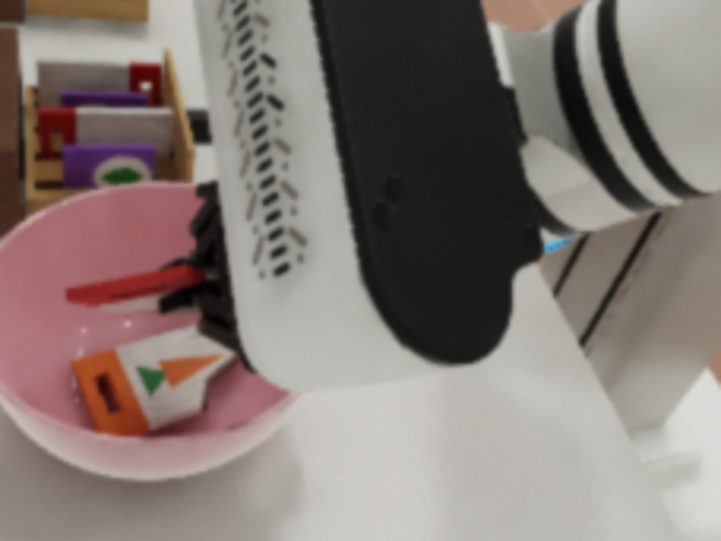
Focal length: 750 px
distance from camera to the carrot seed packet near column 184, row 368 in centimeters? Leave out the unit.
38.6
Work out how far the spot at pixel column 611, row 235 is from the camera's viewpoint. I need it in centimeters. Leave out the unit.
78.5
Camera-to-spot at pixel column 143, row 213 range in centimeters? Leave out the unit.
39.8
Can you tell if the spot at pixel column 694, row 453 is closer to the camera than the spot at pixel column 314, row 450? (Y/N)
N
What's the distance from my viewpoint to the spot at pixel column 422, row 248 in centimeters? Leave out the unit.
11.6
